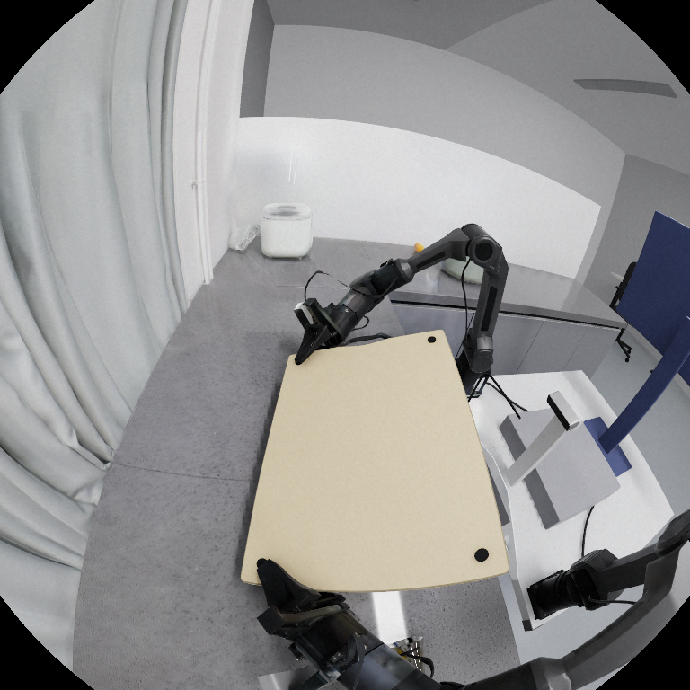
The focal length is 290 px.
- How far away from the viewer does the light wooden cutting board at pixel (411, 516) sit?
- about 26.1 centimetres
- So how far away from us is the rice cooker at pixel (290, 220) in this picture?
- about 101.6 centimetres
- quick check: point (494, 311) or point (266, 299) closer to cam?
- point (494, 311)
